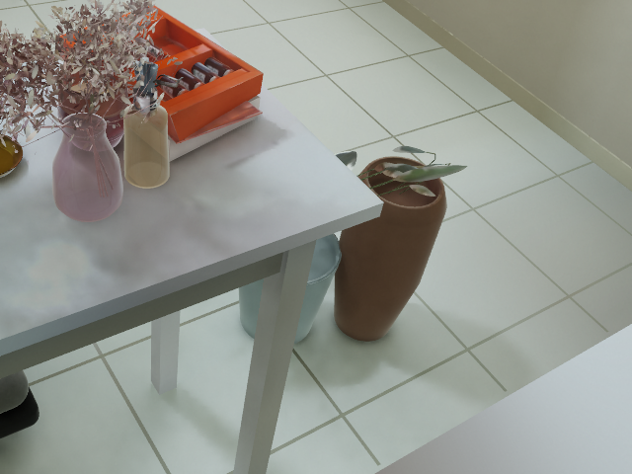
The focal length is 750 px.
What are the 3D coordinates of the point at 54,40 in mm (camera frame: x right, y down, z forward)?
(-263, -197, 758)

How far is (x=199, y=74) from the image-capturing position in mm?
1046

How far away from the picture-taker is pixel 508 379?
6.295ft

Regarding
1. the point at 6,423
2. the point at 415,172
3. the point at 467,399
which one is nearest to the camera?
the point at 415,172

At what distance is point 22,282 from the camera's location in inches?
31.70

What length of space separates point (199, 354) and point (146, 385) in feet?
0.500

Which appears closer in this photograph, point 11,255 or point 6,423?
point 11,255

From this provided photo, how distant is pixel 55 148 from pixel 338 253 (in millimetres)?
908

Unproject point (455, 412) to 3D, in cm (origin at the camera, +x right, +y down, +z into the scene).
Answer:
(33.8, 42.4, 182.1)

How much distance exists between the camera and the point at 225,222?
0.921 m

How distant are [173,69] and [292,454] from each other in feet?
3.166

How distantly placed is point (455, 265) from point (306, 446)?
768 mm

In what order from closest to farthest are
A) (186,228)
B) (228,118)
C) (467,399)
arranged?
1. (186,228)
2. (228,118)
3. (467,399)

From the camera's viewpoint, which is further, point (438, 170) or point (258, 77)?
point (438, 170)

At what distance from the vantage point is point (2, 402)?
1464 mm

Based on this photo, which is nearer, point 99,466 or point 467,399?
point 99,466

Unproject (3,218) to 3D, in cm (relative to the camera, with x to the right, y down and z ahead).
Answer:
(-36.0, -2.1, 86.8)

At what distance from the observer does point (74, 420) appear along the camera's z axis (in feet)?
5.410

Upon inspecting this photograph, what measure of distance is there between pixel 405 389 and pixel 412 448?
0.533 ft

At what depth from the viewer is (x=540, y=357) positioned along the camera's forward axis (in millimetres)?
1988

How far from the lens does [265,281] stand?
107.6cm

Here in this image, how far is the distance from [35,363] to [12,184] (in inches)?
8.67

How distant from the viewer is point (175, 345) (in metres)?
1.631
